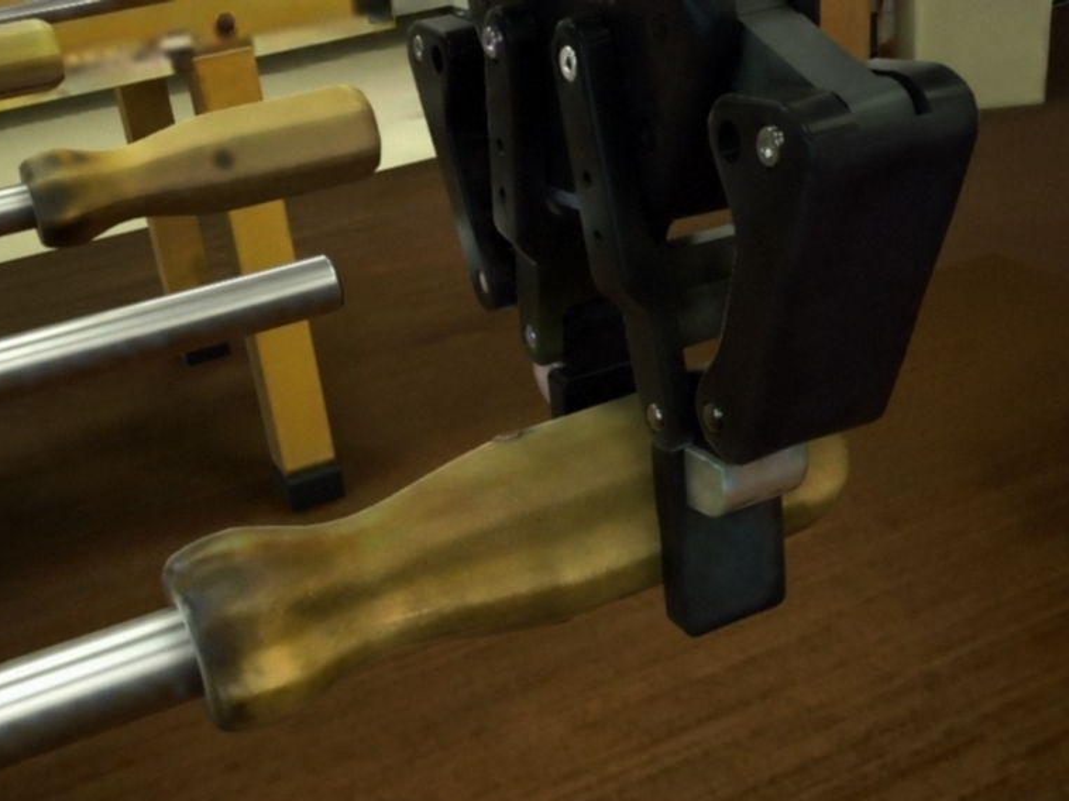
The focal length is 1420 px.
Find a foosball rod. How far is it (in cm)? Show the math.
Position in the image: (451, 560)
Edges: (185, 547), (249, 731)
Apparent span = sqrt((249 - 185)**2 + (731 - 547)**2) = 195 px
Physical span ~ 3.2 cm
Depth = focal length * physical span / apparent span = 1420 * 3.2 / 195 = 23.3 cm
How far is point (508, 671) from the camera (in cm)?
158.3
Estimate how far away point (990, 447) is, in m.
1.899
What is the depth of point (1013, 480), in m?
1.818
